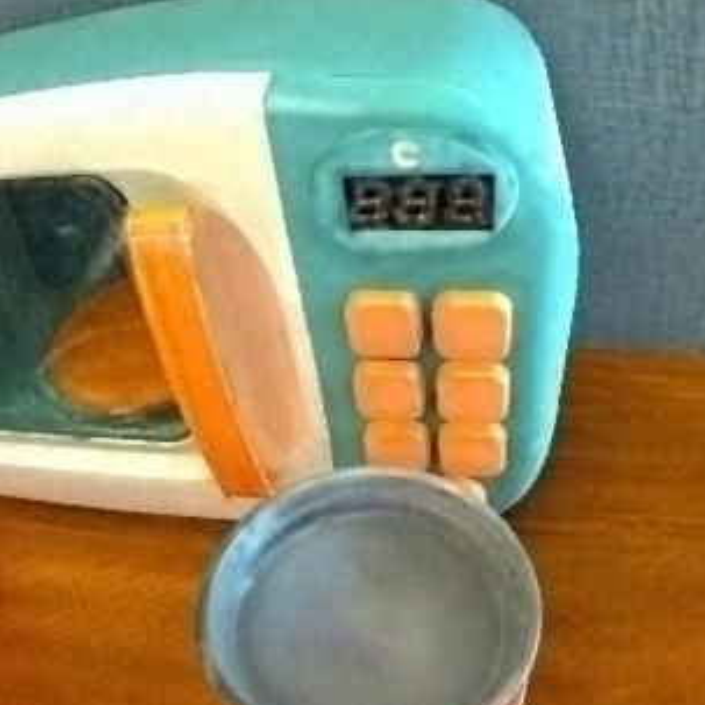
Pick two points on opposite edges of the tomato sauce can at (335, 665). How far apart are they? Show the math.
True size: about 6.3 cm
Edges: (225, 702), (539, 598)
Apparent size = sqrt((539 - 225)^2 + (702 - 598)^2) = 331 px
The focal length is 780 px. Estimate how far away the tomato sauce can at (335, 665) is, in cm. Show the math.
Depth = focal length * true size / apparent size = 780 * 6.3 / 331 = 14.8 cm
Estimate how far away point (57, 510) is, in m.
0.26
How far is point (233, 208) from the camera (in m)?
0.17
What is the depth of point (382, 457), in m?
0.21
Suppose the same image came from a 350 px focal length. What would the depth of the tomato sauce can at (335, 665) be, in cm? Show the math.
Depth = focal length * true size / apparent size = 350 * 6.3 / 331 = 6.7 cm
